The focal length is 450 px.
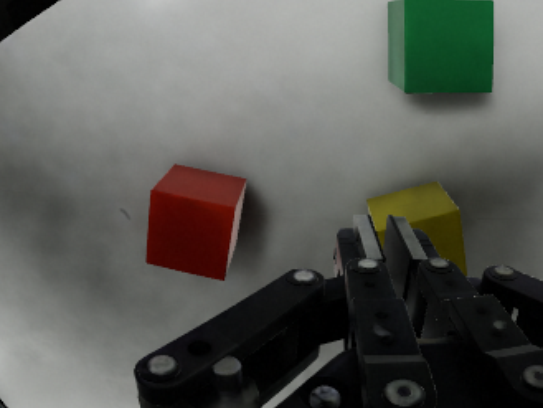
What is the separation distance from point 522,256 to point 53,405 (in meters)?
0.463

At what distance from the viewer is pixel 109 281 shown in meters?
0.336

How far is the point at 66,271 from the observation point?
1.106 feet

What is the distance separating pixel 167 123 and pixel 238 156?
0.167ft

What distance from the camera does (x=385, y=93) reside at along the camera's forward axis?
265 mm

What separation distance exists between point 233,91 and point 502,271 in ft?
0.659

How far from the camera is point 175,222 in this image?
25.4 centimetres

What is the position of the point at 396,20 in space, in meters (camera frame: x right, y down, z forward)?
(0.067, -0.097, 0.220)

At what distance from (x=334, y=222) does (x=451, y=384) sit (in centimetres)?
22.3

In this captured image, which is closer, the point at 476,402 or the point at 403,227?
the point at 476,402

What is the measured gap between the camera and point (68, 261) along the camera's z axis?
33.3cm

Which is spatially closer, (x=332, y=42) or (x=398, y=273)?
(x=398, y=273)

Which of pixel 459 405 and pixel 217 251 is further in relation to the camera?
pixel 217 251

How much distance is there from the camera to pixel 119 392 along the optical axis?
1.270 feet

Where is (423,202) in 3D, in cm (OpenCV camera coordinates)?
(9.1, 0.1, 26.2)

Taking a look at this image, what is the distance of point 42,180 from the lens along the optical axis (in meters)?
0.308

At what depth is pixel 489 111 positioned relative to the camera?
10.37 inches
